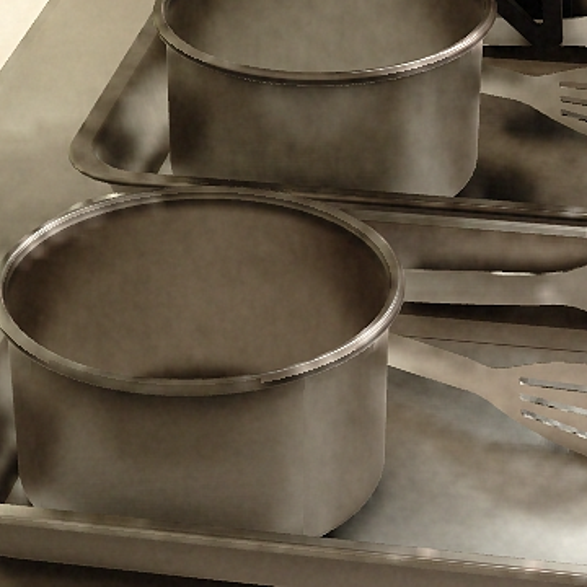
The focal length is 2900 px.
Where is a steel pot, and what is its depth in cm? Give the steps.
Location: (278, 357)
Endpoints: (3, 332), (386, 373)
Span in pixels = sqrt((386 - 3)**2 + (373 - 332)**2) = 385 px
True span ~ 16.1 cm
Depth = focal length * true span / span in pixels = 2900 * 16.1 / 385 = 121.3 cm
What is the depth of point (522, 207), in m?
1.40
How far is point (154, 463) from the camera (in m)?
1.19
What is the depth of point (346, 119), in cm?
143.3
